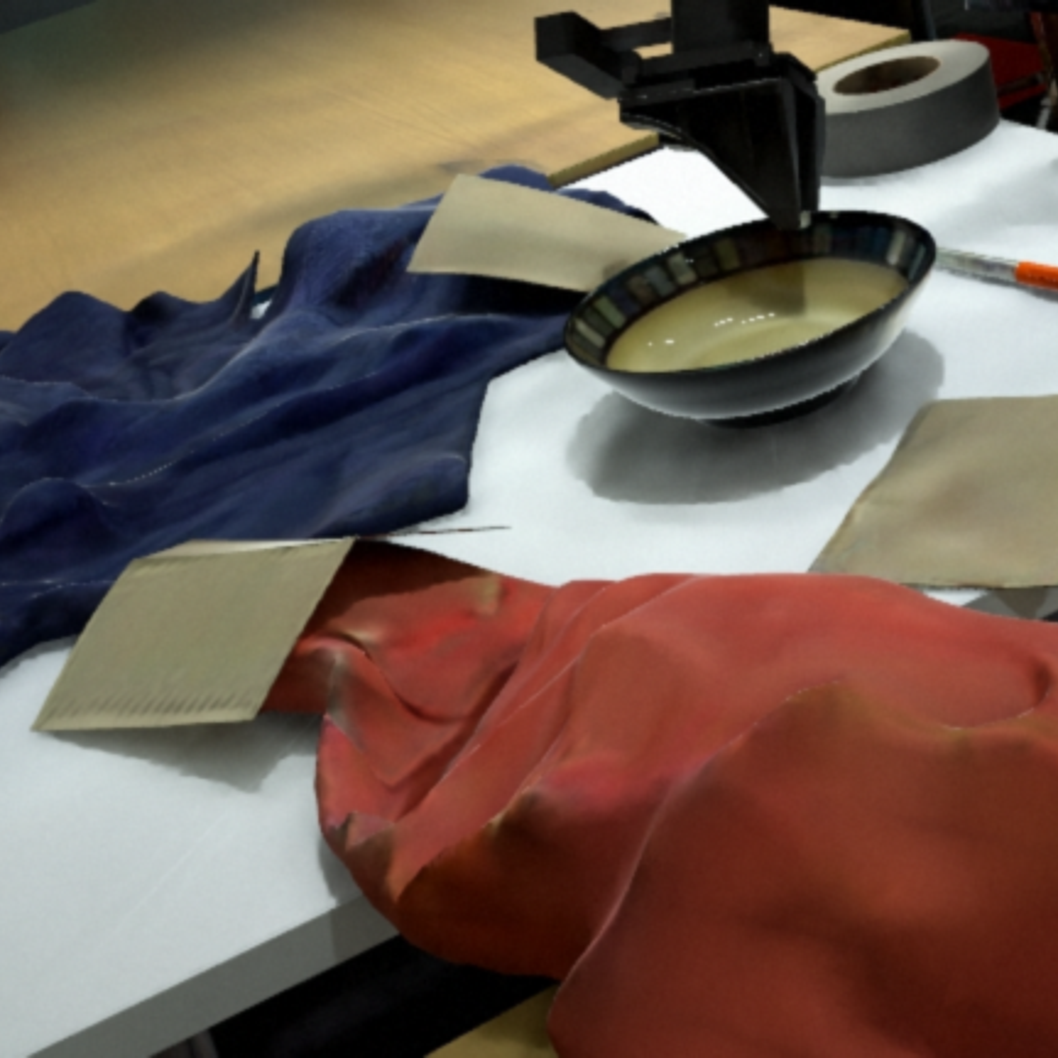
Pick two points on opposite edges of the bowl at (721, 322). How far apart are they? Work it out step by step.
Real size ~ 17.6 cm
Edge pixels: (583, 367), (927, 281)
Size in the image = sqrt((927 - 583)**2 + (367 - 281)**2) = 355 px
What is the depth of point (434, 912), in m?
0.550
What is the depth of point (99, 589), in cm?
87.7
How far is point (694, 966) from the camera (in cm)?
47.0
